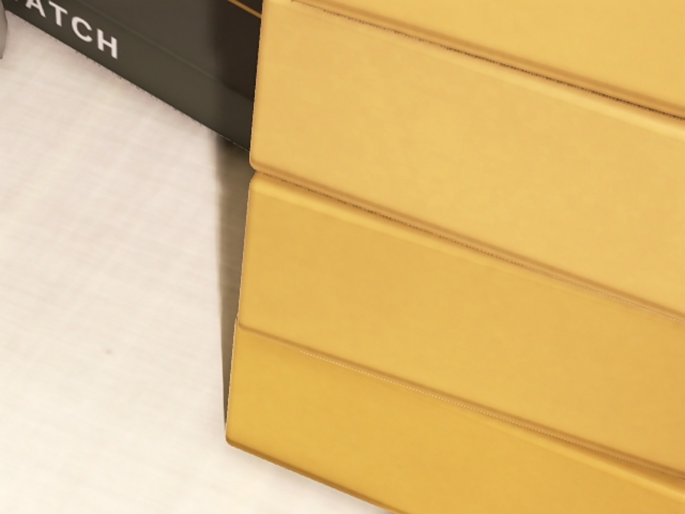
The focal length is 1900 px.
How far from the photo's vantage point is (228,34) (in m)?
0.521

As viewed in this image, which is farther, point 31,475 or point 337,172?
point 31,475

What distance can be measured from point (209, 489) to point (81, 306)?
0.215 feet

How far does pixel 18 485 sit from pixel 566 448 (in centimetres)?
12.4

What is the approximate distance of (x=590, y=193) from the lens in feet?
1.137

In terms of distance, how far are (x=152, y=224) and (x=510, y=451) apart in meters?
0.138

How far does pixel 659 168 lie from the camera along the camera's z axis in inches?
13.25

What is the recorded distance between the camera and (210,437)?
446mm

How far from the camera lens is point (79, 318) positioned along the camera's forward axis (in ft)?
1.540

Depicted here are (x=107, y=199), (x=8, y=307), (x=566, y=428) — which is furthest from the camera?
(x=107, y=199)

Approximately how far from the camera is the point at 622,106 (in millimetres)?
332

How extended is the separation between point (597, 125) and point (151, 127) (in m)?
0.215

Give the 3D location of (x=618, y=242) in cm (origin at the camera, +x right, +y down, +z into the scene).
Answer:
(5.1, -0.3, 35.2)

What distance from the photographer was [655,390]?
1.237 ft

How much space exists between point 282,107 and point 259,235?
0.034 meters

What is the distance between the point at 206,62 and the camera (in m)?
0.513

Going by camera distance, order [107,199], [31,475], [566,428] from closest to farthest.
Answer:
[566,428], [31,475], [107,199]

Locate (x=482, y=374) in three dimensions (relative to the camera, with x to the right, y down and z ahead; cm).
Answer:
(2.9, 2.4, 39.1)

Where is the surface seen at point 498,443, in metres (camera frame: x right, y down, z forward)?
(0.033, 0.040, 0.404)

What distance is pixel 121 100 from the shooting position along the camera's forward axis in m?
0.533

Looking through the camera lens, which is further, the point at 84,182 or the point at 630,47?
the point at 84,182

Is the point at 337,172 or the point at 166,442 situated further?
the point at 166,442

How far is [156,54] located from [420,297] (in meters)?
0.164
